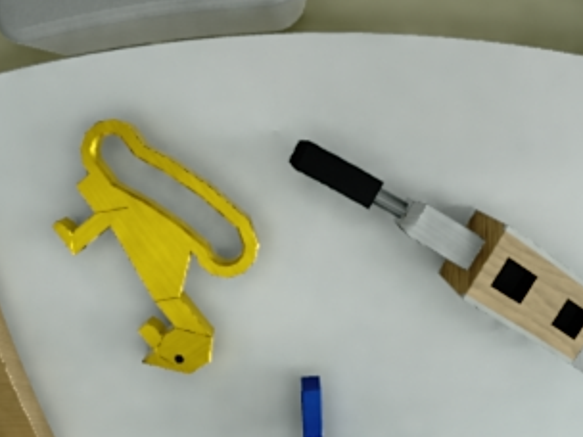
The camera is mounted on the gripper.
1. i need the depth for the wooden block seen at (x=570, y=324)
A rough figure will do. Reply in plain English.
Somewhere near 6 inches.
2. Which one is more distant from the lens: the surface at (x=503, y=229) or the surface at (x=472, y=223)? Reply in plain English.
The surface at (x=472, y=223) is the farther one.
3. The surface at (x=252, y=230) — depth? A rough figure will do. Reply in plain English.
It's about 6 inches away.
4. What's the camera's distance to the surface at (x=582, y=326)? A rough figure will do. Reply in plain English.
Its depth is about 6 inches.
